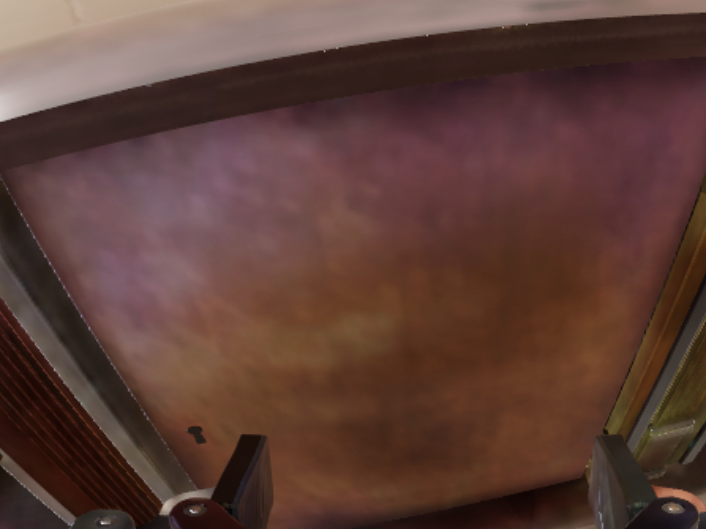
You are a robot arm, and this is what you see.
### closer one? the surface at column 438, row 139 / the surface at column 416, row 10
Pretty sure it's the surface at column 416, row 10.

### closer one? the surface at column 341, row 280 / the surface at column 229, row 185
Pretty sure it's the surface at column 229, row 185.

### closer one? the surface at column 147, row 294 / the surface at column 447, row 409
Pretty sure it's the surface at column 147, row 294.

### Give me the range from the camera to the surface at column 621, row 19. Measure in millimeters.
108 mm.

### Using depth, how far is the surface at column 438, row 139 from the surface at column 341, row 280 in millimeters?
44 mm

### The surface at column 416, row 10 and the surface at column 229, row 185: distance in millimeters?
57 mm

